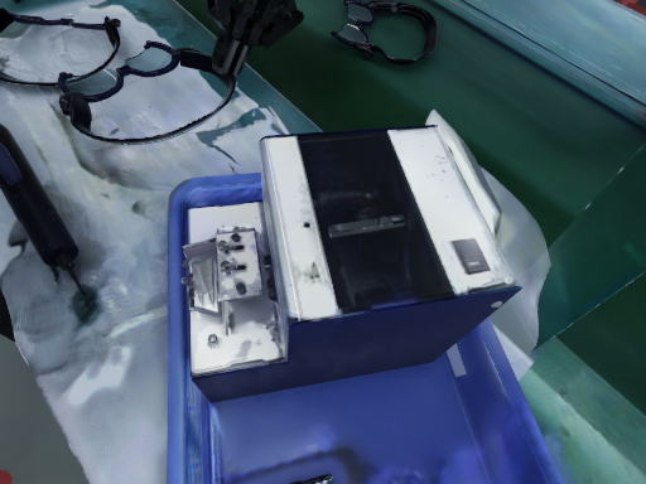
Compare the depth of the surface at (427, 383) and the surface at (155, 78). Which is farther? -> the surface at (155, 78)
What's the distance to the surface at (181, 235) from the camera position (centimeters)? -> about 30.9 cm
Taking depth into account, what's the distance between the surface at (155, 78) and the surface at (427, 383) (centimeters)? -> about 47.3 cm
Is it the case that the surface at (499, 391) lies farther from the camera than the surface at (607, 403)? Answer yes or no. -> no
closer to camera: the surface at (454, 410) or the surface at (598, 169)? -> the surface at (454, 410)
